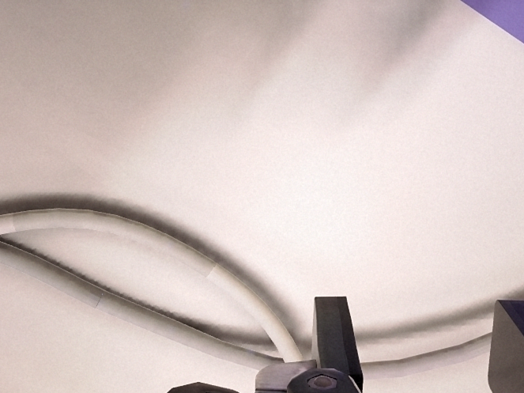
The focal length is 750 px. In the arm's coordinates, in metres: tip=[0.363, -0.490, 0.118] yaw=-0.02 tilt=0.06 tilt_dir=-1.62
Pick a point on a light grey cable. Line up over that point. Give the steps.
Light grey cable: at (56, 273)
Spot straight below the gripper: (358, 165)
Offset right in the picture ≈ -0.122 m
Offset up in the picture ≈ -0.045 m
Picture right, in the arm's axes = (cos(yaw), sin(yaw)) = (cos(-0.02), sin(-0.02)) = (1.000, -0.020)
Picture up, in the arm's axes = (-sin(yaw), cos(yaw)) = (0.020, 1.000)
Move = offset right * picture right + offset up * picture up = -0.122 * (1.000, -0.020) + (-0.045) * (0.020, 1.000) = (-0.123, -0.043) m
Target = tip + move = (0.363, -0.490) + (-0.123, -0.043) = (0.240, -0.533) m
Distance to move = sqrt((-0.123)^2 + (-0.043)^2) = 0.130 m
Lined up already (within 0.02 m)? 0.130 >= 0.02, so no
